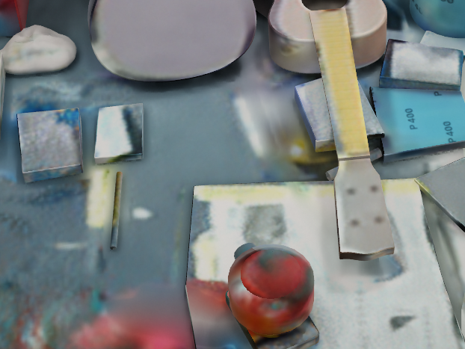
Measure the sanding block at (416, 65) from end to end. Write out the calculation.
True span ≈ 10.7 cm
Opposite edges: (382, 63), (461, 69)
Apparent span = √((461 - 382)² + (69 - 63)²) = 79 px
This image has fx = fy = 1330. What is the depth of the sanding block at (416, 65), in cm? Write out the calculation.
Distance from the camera = focal length × true span / apparent span = 1330 × 10.7 / 79 = 180.1 cm
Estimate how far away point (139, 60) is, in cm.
173.4
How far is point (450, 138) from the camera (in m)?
1.707
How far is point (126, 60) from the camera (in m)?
1.731
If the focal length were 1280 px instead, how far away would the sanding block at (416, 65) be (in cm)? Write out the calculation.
Distance from the camera = focal length × true span / apparent span = 1280 × 10.7 / 79 = 173.4 cm
